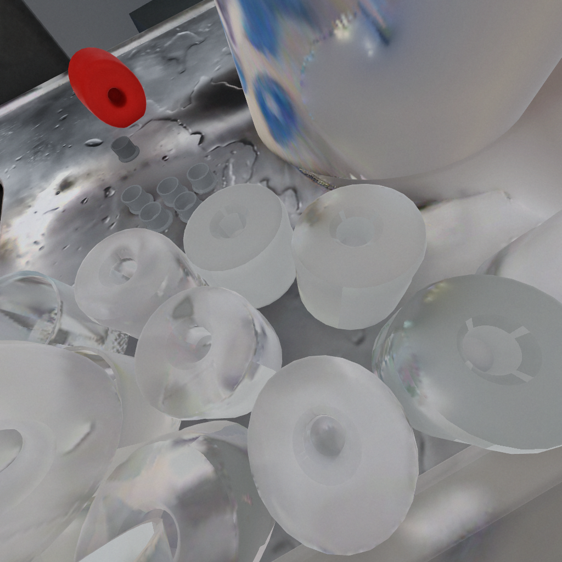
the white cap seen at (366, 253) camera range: 0.10 m
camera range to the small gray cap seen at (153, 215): 0.20 m
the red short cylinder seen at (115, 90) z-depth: 0.25 m
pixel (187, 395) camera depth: 0.09 m
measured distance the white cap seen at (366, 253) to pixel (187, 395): 0.09 m
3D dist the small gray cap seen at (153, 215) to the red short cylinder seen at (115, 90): 0.16 m
